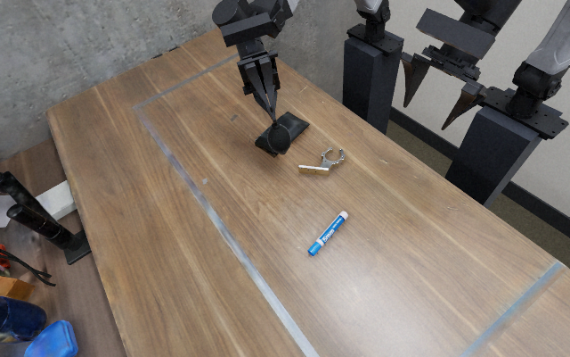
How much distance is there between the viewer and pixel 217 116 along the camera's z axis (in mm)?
931

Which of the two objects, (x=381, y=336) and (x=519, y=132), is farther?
(x=519, y=132)

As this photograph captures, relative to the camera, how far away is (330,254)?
0.64 m

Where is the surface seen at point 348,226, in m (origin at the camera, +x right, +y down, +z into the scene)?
(0.137, 0.102, 0.670)

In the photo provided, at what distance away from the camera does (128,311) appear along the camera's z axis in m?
0.62

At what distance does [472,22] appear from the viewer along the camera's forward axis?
0.43 meters

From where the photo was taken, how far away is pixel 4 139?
1.06 m

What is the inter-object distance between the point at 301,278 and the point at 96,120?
2.722 feet

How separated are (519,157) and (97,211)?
1081 millimetres

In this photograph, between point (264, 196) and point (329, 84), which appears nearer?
point (264, 196)

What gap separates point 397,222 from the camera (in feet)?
2.17

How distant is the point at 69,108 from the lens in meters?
1.05

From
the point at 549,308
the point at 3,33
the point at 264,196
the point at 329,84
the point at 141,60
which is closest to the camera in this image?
the point at 549,308

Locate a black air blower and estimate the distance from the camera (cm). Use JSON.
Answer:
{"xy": [283, 142], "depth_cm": 67.7}

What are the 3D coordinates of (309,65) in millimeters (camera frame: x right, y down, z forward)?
(131, -605, 1674)

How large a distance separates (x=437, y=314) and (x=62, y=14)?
1.25 meters

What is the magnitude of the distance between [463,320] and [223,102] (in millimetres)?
816

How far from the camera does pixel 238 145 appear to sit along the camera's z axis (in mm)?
851
